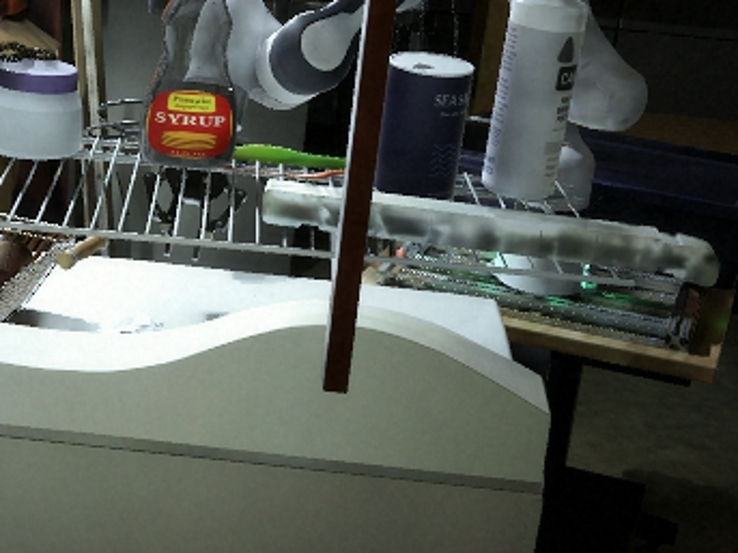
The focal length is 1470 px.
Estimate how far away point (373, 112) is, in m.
1.246
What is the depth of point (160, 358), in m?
1.617
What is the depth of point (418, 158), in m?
1.467
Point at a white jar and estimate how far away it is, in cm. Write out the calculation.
Location: (33, 115)
Edge pixels: (26, 159), (34, 92)
Size in the image = sqrt((34 - 26)**2 + (159 - 92)**2) = 67 px
True size ~ 6.8 cm
Depth = focal length * true size / size in the image = 1470 * 6.8 / 67 = 149.2 cm
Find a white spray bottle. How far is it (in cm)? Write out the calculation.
Location: (511, 162)
Edge pixels: (503, 55), (576, 69)
Size in the image = sqrt((576 - 503)**2 + (69 - 55)**2) = 74 px
True size ~ 7.4 cm
Depth = focal length * true size / size in the image = 1470 * 7.4 / 74 = 147.0 cm
